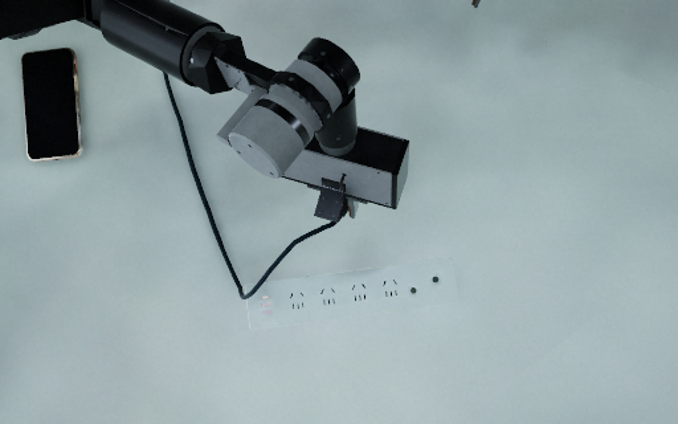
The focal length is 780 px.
Depth reading at the white power strip at (395,278)? Use a full sentence.
Answer:
The distance between the lens and the white power strip at (395,278) is 1.032 m.
Estimate the distance from the camera to the surface at (636,141). Use a full sentence.
Answer:
The image puts the surface at (636,141) at a depth of 1.047 m.
What is the depth value of the dark phone at (58,142)? Use a full sentence.
Answer:
The dark phone at (58,142) sits 1.047 m from the camera.
